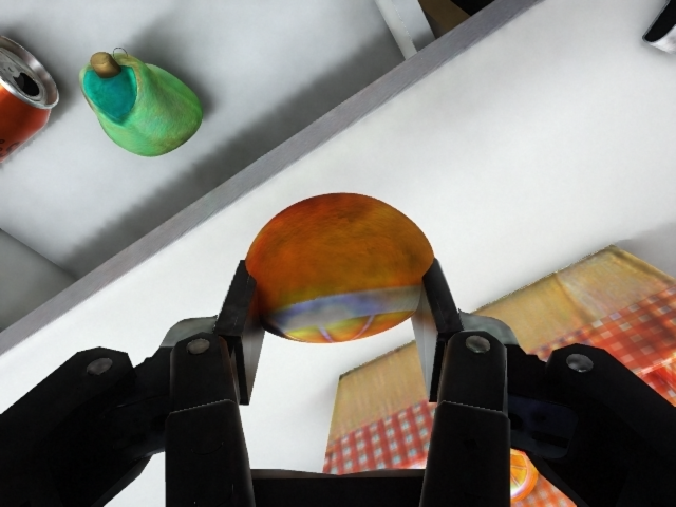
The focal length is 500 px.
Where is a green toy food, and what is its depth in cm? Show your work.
Position in the image: (131, 120)
Endpoints: (109, 137), (163, 69)
Span in the image = √((163 - 109)² + (137 - 69)²) = 87 px
Physical span ≈ 6.0 cm
Distance = focal length · physical span / span in the image = 500 · 6.0 / 87 = 34.5 cm
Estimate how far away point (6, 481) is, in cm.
7.6
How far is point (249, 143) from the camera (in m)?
0.421
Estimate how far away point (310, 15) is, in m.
0.365
